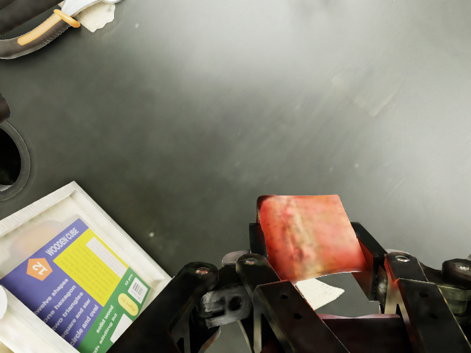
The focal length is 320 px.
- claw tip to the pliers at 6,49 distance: 27 cm
